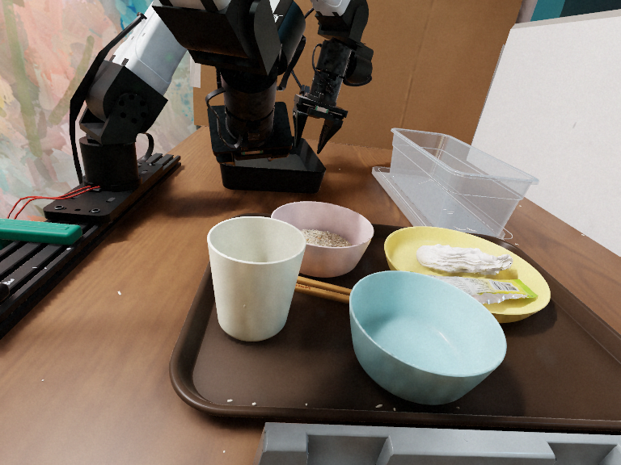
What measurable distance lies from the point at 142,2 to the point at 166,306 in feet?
2.964

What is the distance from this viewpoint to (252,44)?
0.940 feet

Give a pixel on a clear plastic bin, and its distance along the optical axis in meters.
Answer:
[434,173], 0.527 meters

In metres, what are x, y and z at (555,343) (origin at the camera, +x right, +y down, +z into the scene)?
(0.237, 0.107, 0.332)

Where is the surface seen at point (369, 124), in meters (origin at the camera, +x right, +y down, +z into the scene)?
(0.170, -0.313, 0.995)

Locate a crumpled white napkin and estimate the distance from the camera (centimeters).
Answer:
(487, 264), 40.8 centimeters

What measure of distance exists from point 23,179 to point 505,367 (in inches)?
53.70

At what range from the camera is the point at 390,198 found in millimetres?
649

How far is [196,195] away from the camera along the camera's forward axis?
21.52 inches

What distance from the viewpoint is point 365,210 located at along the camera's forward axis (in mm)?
583

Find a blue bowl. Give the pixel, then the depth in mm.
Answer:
[394, 343], 298 mm

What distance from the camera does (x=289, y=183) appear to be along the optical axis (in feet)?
1.945

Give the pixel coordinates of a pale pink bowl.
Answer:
(327, 216)

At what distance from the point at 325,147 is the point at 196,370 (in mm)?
793

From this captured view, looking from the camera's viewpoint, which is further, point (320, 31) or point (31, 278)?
point (320, 31)

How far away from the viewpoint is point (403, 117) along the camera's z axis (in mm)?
986

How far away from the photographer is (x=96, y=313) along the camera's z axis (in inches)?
11.64

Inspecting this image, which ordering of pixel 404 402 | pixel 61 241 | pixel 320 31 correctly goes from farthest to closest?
pixel 320 31
pixel 61 241
pixel 404 402

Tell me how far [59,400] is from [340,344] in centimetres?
20.3

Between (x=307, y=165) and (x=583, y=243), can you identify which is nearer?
(x=583, y=243)

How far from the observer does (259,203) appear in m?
0.552
